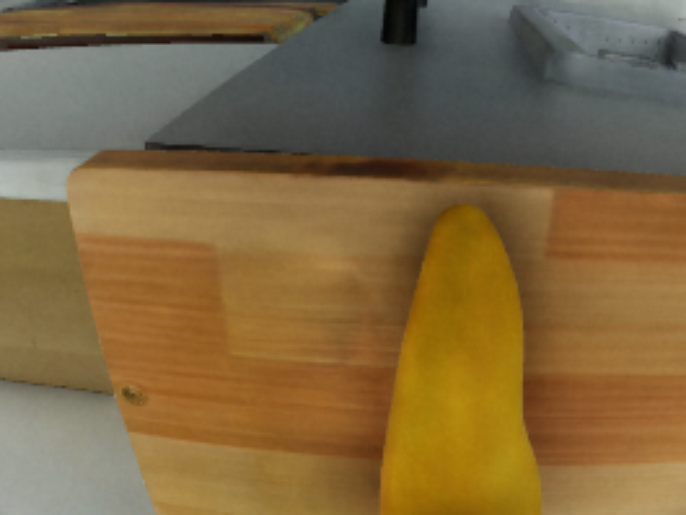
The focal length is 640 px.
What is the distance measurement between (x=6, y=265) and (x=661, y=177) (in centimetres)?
26.4

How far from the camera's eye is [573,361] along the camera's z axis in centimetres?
13.7

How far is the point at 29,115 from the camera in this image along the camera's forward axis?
18.0 centimetres

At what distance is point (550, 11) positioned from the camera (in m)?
0.334

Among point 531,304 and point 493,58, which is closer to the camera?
point 531,304

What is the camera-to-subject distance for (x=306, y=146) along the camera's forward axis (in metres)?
0.142

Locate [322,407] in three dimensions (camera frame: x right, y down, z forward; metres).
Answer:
(-0.006, 0.036, 0.154)

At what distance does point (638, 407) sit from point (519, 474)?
4.0 cm

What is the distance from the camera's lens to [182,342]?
15.1 centimetres

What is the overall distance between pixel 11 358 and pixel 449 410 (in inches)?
10.79

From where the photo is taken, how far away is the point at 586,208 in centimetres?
12.0

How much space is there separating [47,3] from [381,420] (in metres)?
0.636

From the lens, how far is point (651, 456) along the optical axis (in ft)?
0.488

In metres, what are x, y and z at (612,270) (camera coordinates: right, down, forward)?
(0.056, 0.003, 0.125)

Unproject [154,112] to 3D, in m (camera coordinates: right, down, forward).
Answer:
(-0.055, -0.040, 0.176)

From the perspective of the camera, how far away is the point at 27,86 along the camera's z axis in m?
0.214

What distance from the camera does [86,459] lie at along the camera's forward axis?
27.3 centimetres

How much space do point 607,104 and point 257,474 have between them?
15.6 cm

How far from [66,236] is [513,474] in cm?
20.3
